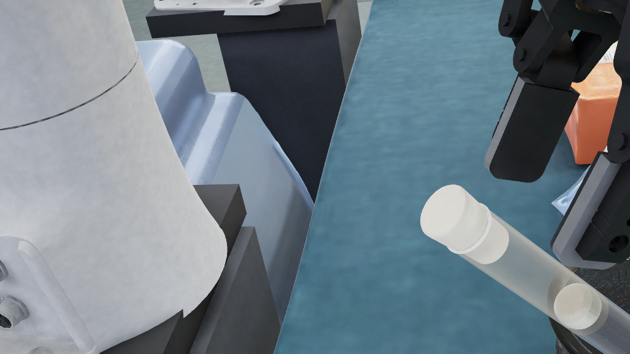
Compared with the clear test tube located at (537, 276), is pixel (60, 239) farther from the camera? Yes or no?
Yes
Depth check: which is nearer the camera, pixel (223, 342) or pixel (70, 179)?
Pixel (70, 179) is nearer the lens.
How far is pixel (576, 123) from where the picture was taken? No need to be exact.
Roughly 51 centimetres.
Guess how far pixel (416, 199) is from the lens. No need to be exact.
Pixel (416, 199) sits about 52 centimetres away.
